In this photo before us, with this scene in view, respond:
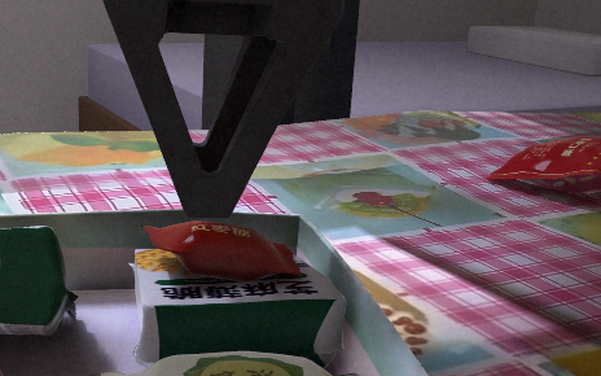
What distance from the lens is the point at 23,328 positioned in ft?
0.883

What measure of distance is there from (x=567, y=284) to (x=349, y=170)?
0.593 ft

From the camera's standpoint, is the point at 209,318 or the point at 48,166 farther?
the point at 48,166

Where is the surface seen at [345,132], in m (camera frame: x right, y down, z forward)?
(0.032, -0.040, 0.612)

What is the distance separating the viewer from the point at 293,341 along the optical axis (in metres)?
0.271

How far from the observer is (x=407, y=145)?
0.589 metres

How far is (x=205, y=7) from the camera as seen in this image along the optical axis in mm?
236

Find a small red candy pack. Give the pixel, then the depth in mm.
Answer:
(235, 261), 276 mm

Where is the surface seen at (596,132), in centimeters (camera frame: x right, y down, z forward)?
(23.8, -4.4, 69.2)

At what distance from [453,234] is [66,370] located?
23.4cm

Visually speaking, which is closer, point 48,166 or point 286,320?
point 286,320

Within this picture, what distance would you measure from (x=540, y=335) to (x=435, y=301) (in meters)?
0.045

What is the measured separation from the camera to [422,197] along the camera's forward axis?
49.3 cm

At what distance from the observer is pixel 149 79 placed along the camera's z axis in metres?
0.240

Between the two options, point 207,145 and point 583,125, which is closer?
point 207,145

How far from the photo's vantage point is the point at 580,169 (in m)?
0.495

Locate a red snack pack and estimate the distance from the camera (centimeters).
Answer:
(560, 160), 51.4 centimeters

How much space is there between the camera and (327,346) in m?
0.272

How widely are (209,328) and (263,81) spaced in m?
0.079
